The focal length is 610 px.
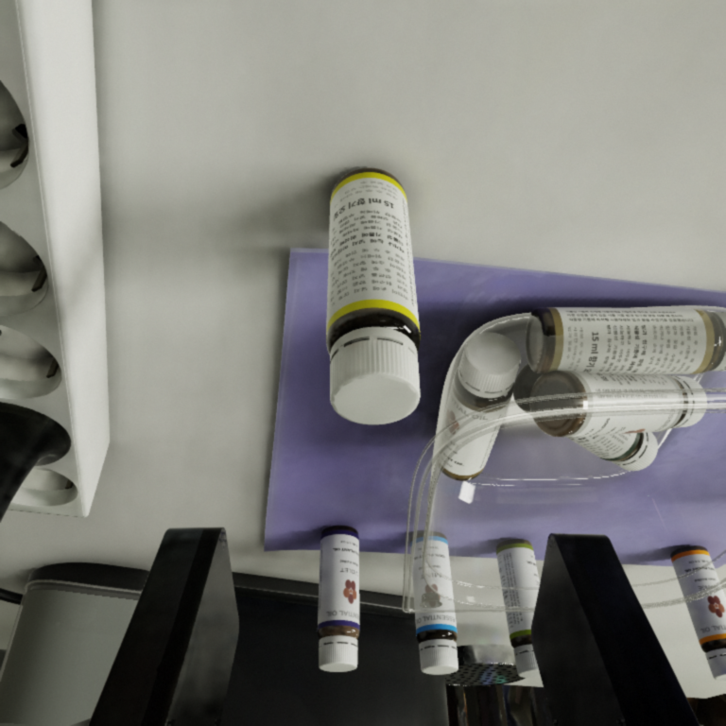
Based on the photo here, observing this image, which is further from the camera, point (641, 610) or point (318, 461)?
point (318, 461)

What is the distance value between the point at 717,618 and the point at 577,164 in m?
0.328

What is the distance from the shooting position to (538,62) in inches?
6.27

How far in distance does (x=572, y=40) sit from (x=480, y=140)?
0.034 meters

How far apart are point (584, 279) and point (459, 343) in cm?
5.3

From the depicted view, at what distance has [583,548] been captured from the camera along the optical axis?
0.250 feet

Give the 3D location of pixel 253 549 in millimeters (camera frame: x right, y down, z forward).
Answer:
(-73, 125, 409)

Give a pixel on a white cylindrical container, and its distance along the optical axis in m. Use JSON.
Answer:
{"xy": [354, 278], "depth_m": 0.152}

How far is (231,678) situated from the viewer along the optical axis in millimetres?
408

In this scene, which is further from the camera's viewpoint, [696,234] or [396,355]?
[696,234]

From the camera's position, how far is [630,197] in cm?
19.3

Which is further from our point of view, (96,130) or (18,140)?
(96,130)

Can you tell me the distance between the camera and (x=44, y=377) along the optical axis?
0.206 metres

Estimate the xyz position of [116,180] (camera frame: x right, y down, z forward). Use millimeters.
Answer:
(-75, -55, 185)

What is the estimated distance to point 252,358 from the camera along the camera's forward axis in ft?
0.828

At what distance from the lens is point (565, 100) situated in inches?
6.59

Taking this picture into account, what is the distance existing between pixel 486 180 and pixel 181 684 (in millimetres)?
163

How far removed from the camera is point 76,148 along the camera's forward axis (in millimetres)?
153
